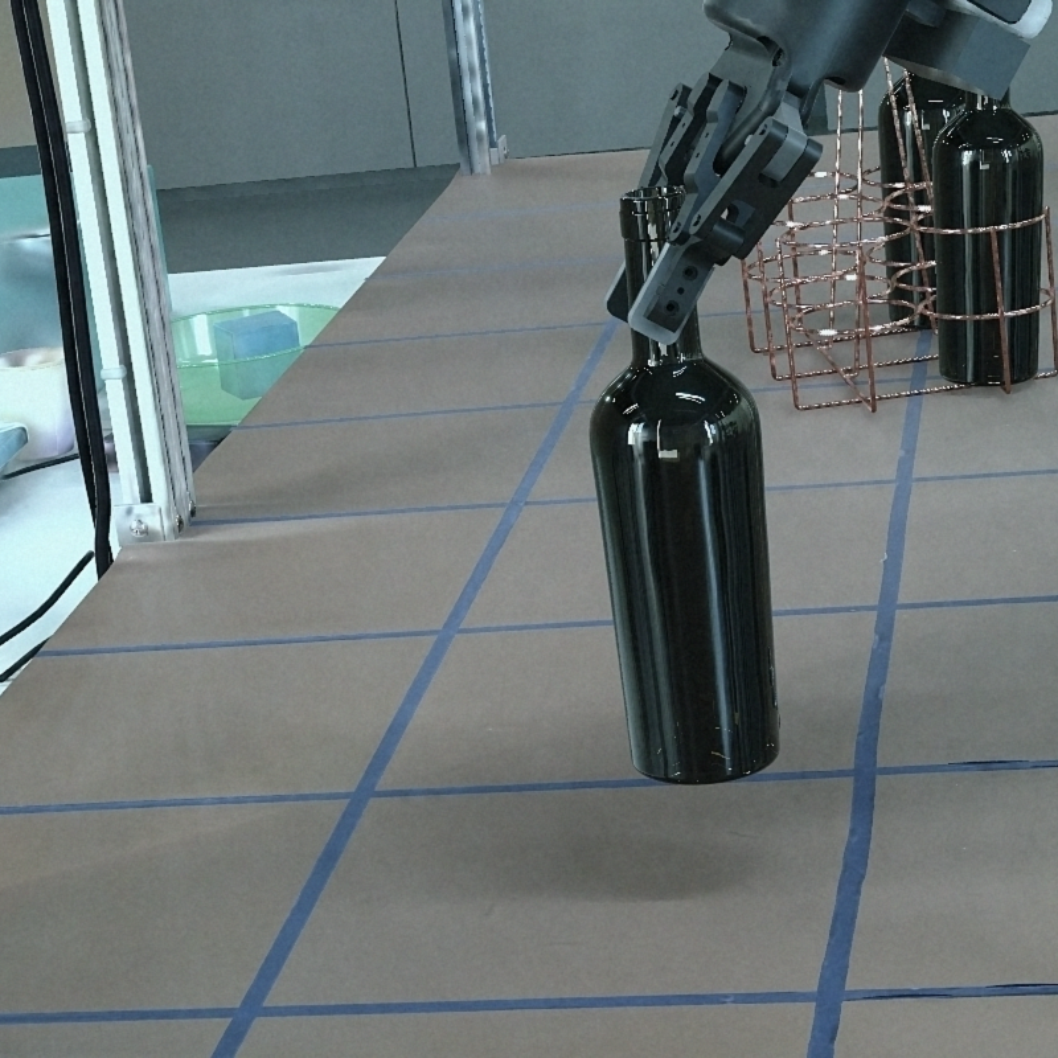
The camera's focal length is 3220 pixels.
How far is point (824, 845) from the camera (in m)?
1.43
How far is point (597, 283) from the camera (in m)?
2.60
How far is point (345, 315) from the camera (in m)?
2.60
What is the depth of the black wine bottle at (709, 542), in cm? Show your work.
True size ≈ 6.9 cm
Endpoints: (604, 557), (768, 535)
Apparent size = √((768 - 604)² + (557 - 535)²) = 165 px
Distance = focal length · true size / apparent size = 3220 · 6.9 / 165 = 134.7 cm
